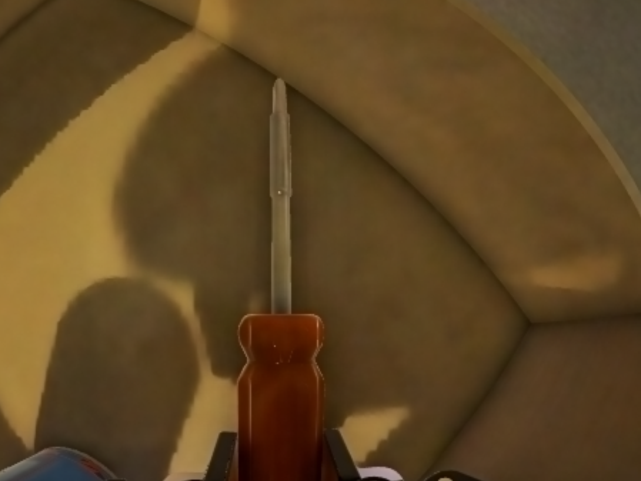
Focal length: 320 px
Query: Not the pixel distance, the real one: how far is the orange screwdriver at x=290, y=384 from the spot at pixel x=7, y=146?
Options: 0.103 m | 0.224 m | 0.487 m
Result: 0.224 m
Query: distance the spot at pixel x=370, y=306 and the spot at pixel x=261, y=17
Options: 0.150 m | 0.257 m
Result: 0.150 m
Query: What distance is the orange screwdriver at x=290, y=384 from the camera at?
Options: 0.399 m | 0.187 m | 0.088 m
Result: 0.088 m
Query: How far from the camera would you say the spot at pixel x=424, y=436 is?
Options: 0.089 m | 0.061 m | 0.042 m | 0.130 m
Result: 0.130 m
